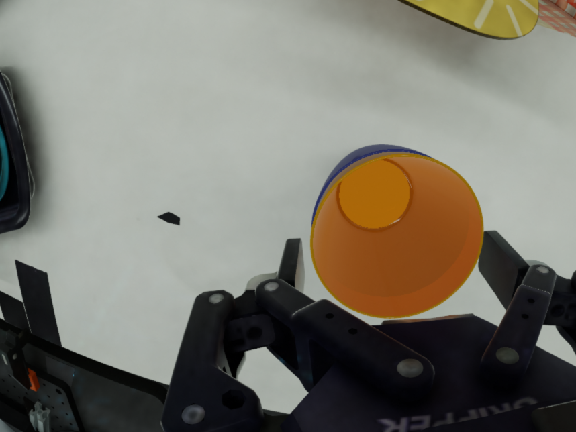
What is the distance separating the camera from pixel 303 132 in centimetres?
22.9

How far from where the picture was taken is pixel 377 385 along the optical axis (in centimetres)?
7.3

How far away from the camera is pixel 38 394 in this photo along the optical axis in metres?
0.366

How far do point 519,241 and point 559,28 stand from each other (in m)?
0.171

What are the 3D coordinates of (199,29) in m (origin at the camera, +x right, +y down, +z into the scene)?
(-0.060, -0.123, 0.209)

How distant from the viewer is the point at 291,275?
12.8 centimetres

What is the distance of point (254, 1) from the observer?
199 mm

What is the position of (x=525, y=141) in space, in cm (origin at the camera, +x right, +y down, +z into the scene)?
(16.8, -5.7, 21.1)

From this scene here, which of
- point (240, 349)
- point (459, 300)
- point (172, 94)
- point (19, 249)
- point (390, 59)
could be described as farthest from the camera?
point (19, 249)

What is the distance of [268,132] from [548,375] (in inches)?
8.11

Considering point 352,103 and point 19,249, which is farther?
point 19,249

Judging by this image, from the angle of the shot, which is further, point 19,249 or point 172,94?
point 19,249

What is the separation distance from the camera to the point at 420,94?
210 mm

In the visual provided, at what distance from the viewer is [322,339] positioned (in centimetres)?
8.8

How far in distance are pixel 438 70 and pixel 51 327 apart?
444 millimetres

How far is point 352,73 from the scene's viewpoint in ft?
0.692

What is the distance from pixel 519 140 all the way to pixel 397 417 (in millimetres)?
226
